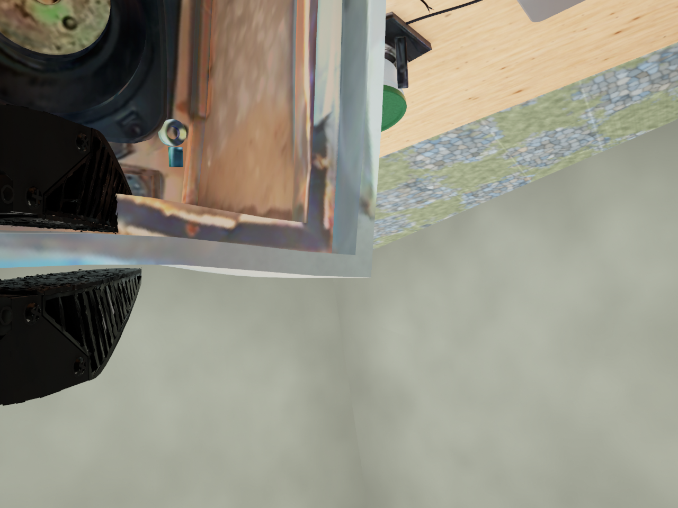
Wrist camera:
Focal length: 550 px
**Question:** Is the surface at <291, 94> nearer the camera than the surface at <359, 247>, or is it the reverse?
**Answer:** It looks like the surface at <359, 247> is nearer.

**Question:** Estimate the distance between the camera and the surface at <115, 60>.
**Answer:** It's roughly 29.3 centimeters from the lens.

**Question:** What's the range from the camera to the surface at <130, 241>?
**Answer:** 15.2 centimeters, roughly.

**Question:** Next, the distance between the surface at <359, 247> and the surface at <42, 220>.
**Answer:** That's roughly 10.5 centimeters.

